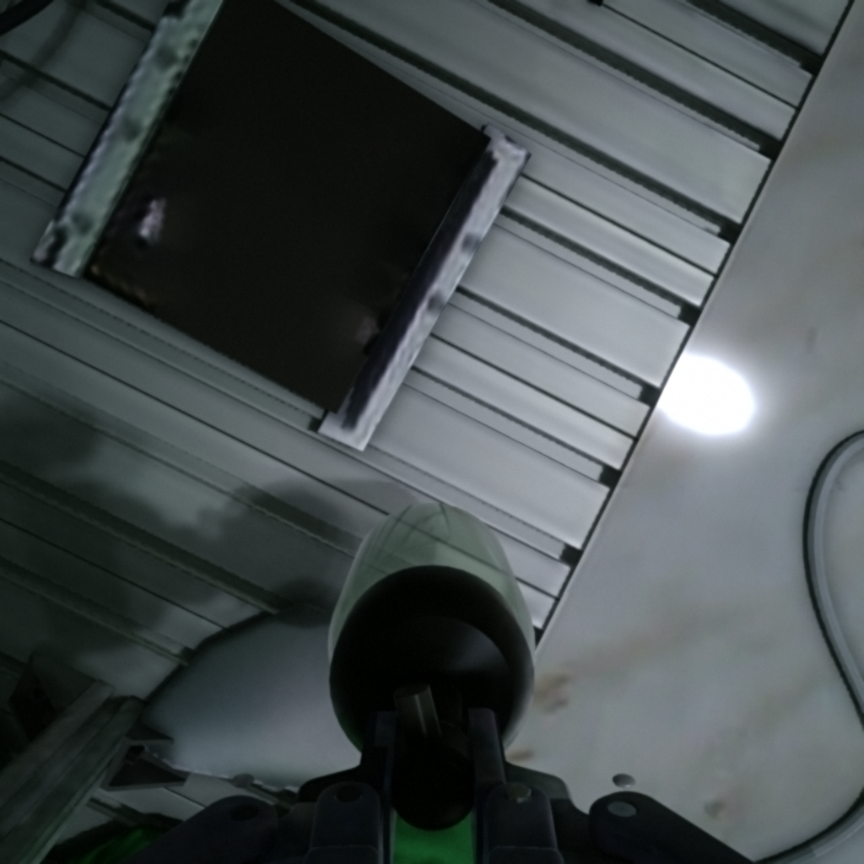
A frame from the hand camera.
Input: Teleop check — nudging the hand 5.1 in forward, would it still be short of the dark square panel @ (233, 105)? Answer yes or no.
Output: Yes.
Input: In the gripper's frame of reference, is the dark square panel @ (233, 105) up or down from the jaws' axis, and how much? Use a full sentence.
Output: To bring the jaws onto the dark square panel @ (233, 105) vertically in the wrist view, the gripper should travel 8.5 in up.
